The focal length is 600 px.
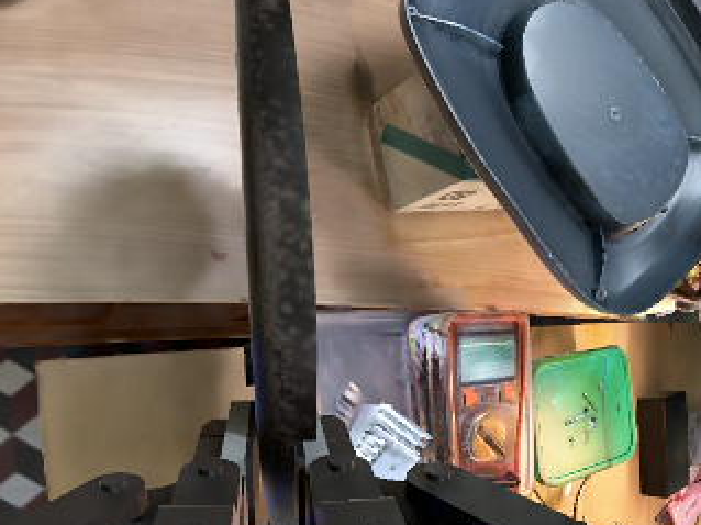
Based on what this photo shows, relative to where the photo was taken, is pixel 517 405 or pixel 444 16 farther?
pixel 517 405

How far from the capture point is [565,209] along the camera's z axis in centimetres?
41.5

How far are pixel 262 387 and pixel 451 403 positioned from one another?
1.128 ft

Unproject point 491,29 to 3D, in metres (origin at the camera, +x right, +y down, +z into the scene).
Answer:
(0.104, -0.167, 0.404)

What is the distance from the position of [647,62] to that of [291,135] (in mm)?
434

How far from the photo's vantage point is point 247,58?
12.4cm

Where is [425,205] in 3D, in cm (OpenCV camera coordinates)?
(6.2, -4.8, 49.8)

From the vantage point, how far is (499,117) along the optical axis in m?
0.401

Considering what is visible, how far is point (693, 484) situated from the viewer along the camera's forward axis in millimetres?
770

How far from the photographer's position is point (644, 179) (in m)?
0.410

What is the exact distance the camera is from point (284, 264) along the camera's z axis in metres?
0.113

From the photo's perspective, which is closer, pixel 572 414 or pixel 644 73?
pixel 644 73

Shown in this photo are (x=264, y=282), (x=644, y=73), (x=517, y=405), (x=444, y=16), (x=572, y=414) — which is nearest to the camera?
(x=264, y=282)

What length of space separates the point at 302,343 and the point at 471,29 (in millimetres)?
328

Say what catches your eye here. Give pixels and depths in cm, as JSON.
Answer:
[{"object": "flat black panel", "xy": [260, 113], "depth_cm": 11.9}]

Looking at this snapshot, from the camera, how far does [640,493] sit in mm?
723

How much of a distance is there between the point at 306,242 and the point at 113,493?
0.195 ft

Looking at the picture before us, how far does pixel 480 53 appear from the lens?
1.309ft
